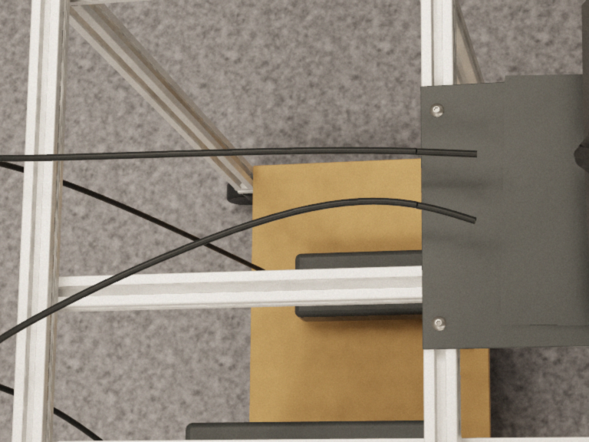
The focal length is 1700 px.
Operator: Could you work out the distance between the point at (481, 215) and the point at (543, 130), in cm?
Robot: 6
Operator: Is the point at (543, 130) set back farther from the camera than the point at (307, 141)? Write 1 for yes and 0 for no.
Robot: 0
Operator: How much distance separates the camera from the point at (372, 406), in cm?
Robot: 157
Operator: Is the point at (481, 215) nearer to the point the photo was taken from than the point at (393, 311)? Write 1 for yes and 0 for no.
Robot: 1
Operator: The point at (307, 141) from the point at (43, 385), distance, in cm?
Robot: 72
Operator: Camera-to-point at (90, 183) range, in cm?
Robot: 177
